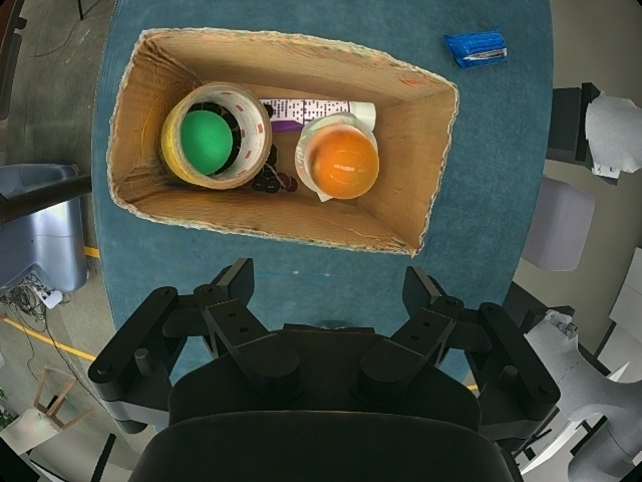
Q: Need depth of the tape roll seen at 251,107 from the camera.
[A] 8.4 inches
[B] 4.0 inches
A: [A]
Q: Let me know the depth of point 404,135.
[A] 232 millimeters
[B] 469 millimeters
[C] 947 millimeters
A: [A]
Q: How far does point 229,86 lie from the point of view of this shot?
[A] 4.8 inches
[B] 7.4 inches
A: [B]
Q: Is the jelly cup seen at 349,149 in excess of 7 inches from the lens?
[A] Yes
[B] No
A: [A]
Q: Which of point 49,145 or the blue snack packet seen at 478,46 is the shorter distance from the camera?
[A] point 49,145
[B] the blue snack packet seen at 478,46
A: [B]
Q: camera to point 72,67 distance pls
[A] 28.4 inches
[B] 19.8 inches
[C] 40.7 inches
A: [A]
